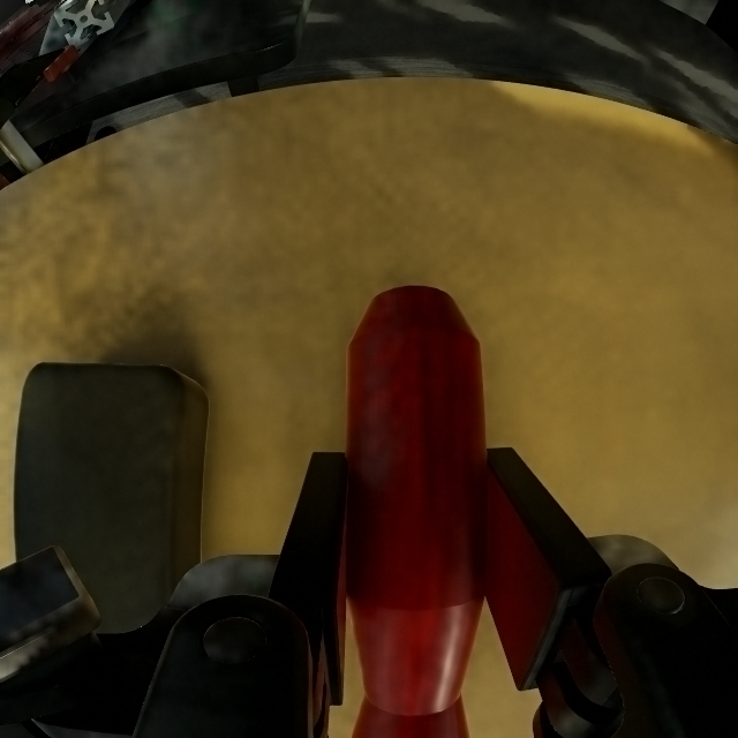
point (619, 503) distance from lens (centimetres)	9.1
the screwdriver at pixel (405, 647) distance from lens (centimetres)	4.7
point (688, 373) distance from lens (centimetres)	10.2
